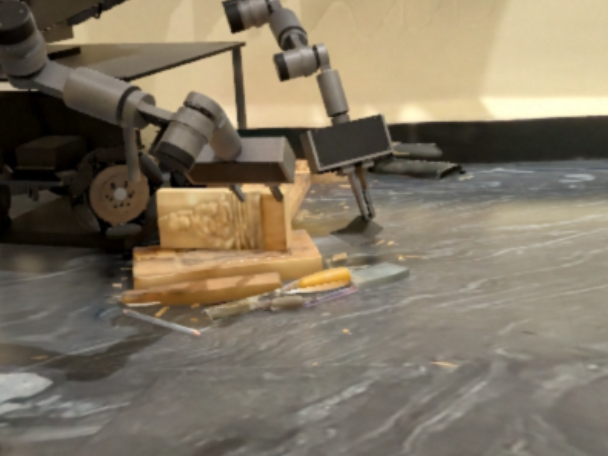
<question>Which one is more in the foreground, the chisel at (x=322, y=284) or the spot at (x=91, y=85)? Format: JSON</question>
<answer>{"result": "spot at (x=91, y=85)"}</answer>
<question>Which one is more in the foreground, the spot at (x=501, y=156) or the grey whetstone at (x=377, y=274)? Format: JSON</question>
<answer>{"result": "grey whetstone at (x=377, y=274)"}</answer>
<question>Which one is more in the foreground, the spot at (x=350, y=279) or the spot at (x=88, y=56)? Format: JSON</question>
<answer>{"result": "spot at (x=350, y=279)"}</answer>
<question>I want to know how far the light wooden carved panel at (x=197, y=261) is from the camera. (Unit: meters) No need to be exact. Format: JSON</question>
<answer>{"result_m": 1.8}</answer>
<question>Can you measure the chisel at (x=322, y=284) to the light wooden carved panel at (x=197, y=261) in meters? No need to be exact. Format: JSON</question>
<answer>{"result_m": 0.2}</answer>
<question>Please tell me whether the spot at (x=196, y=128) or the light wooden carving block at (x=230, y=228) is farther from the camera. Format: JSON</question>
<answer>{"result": "light wooden carving block at (x=230, y=228)"}</answer>
